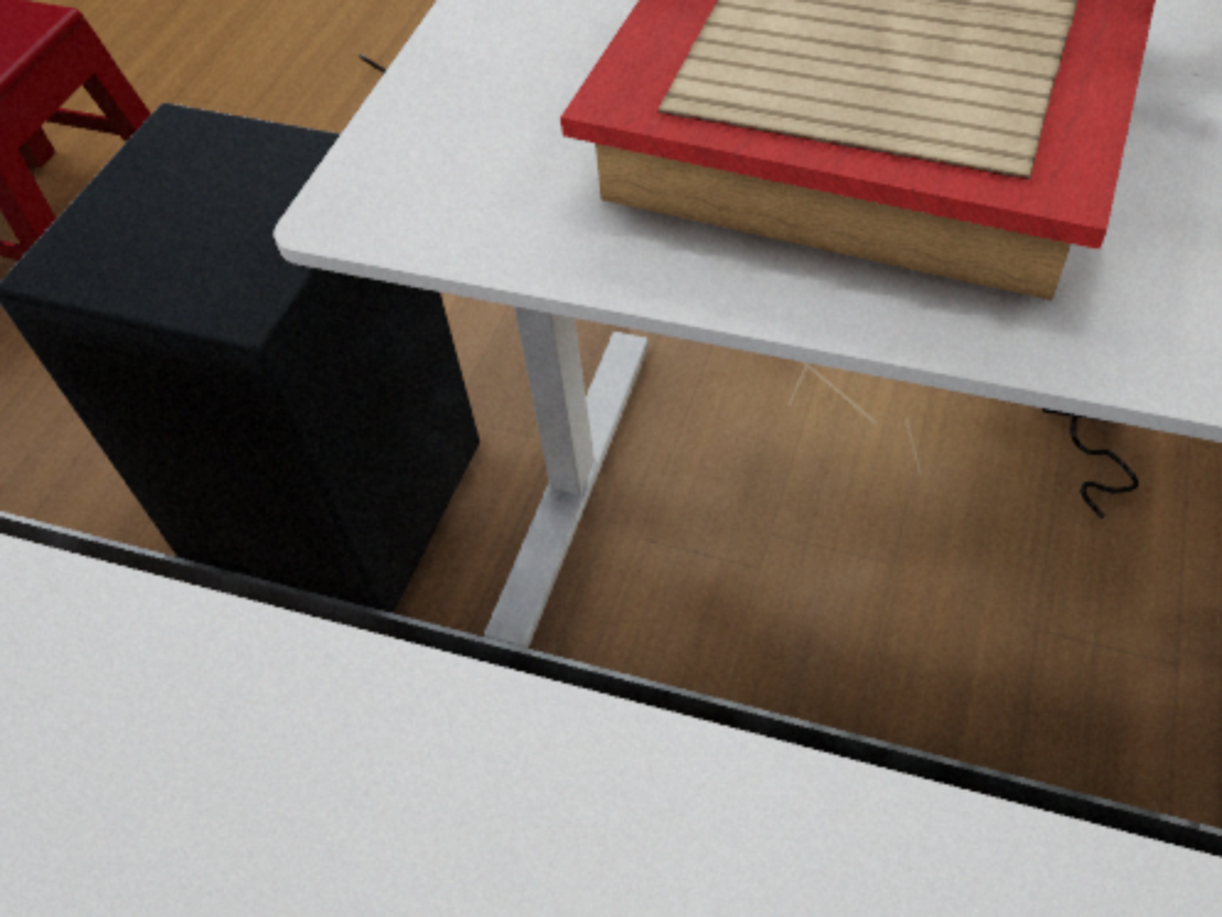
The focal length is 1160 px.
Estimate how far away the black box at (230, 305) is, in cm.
150.8
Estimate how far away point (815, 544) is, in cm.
169.9
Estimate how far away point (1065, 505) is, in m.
1.719
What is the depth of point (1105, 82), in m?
0.966
